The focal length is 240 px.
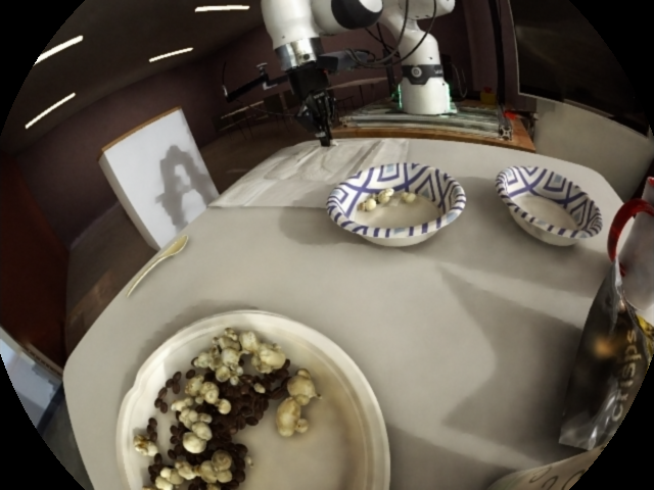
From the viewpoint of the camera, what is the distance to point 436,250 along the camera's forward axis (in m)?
0.21

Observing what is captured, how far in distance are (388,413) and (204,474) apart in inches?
4.95

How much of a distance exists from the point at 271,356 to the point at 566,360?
223 millimetres

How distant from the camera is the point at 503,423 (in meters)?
0.09

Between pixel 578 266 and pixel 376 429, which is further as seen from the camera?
pixel 578 266

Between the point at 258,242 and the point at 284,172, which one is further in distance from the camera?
the point at 284,172

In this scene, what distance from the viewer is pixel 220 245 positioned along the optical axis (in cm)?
30.6

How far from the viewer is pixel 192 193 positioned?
73.72 inches

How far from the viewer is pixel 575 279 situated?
0.14m

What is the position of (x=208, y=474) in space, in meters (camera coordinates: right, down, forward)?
(-0.073, 0.143, 0.084)

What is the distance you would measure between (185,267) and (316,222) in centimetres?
19.1

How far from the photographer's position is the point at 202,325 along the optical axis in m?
0.18

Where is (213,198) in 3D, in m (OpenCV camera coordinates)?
(-1.095, -0.447, 2.074)

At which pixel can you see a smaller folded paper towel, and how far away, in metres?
[321, 158], 0.446 metres

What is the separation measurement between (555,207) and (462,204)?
6.90 inches

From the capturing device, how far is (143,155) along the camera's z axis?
4.555ft

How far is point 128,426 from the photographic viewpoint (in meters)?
0.11

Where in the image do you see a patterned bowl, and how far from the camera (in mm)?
[406,224], 250 mm

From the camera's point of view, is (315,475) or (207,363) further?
(207,363)

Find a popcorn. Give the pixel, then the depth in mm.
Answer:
(232, 359), 153 mm
